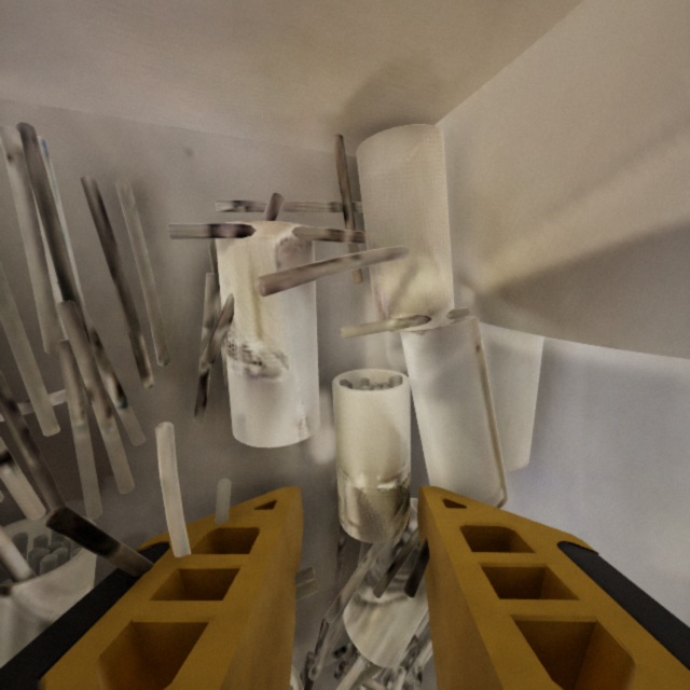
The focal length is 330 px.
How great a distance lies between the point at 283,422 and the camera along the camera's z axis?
0.068 m

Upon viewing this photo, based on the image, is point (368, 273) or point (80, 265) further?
point (368, 273)

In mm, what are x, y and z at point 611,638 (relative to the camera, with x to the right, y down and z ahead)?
(32, 35, 39)

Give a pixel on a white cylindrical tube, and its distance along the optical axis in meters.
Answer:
[374,507], 0.082 meters

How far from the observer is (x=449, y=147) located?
0.292 feet

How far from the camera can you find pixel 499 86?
71 mm

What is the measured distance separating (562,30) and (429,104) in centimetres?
2.5

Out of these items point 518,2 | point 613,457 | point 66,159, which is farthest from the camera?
point 613,457

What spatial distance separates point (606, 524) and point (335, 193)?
0.390ft

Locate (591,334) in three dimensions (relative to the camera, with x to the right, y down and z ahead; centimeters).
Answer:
(4.8, -0.2, 6.4)

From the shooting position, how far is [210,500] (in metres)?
0.087

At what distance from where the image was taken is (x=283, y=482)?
0.308 feet

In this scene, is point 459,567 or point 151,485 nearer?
point 459,567

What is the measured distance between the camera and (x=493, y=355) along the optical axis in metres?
0.095

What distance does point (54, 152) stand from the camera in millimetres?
63

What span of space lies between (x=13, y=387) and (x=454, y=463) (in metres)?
0.099

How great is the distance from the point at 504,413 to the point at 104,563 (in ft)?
0.368

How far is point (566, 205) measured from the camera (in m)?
0.063
